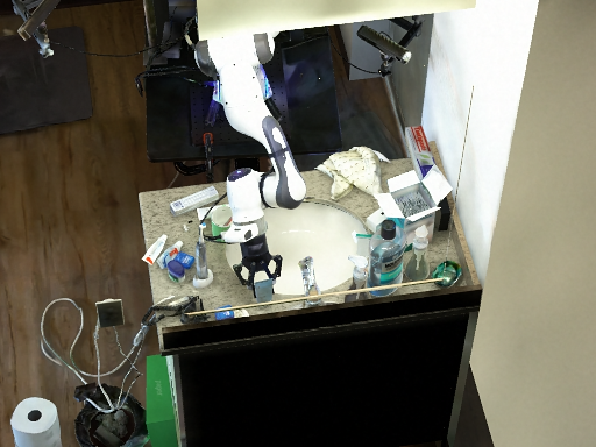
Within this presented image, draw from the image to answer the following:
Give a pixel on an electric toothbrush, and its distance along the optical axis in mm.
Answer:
[199,249], 4119 mm

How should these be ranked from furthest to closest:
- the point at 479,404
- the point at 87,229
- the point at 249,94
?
the point at 87,229, the point at 479,404, the point at 249,94

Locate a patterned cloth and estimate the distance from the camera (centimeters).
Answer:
(366, 163), 444.5 centimeters

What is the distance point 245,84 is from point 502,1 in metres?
0.782

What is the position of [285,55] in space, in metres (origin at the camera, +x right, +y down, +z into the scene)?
(-0.040, -0.546, 4.866)

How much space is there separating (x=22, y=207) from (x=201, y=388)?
1.497 meters

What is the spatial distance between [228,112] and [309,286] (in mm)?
527

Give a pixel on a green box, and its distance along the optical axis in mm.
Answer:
[158, 382], 4562 mm

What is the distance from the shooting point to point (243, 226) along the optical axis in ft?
13.353

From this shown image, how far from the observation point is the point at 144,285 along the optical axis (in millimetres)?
5287

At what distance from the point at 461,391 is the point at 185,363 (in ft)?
3.047

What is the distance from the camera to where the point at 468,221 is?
4221 mm

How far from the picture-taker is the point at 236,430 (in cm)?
452.5

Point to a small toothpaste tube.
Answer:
(162, 261)

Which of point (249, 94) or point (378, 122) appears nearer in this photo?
point (249, 94)

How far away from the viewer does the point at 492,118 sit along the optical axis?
3806 mm

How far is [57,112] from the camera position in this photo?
5770 mm

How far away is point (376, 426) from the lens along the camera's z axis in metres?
4.660

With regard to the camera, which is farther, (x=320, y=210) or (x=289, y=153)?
(x=320, y=210)

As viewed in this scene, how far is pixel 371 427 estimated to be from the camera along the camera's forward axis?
183.49 inches

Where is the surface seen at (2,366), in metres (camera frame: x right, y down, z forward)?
(-1.000, 0.483, 5.075)
